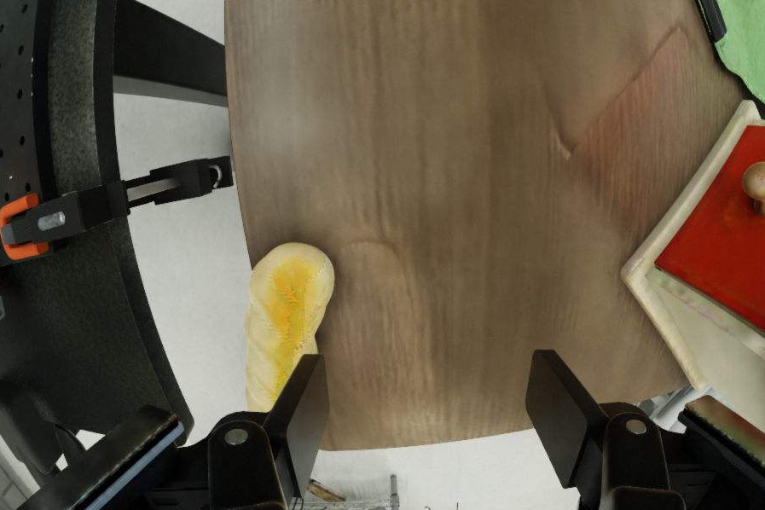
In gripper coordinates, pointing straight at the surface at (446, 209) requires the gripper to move up.
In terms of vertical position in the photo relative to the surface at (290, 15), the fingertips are further down.
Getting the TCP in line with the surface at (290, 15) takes 0.053 m to the left and 0.128 m up.
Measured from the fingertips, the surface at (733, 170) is 0.188 m away.
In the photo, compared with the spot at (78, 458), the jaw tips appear higher.
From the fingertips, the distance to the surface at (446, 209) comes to 0.070 m.
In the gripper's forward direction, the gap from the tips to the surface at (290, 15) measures 0.039 m.
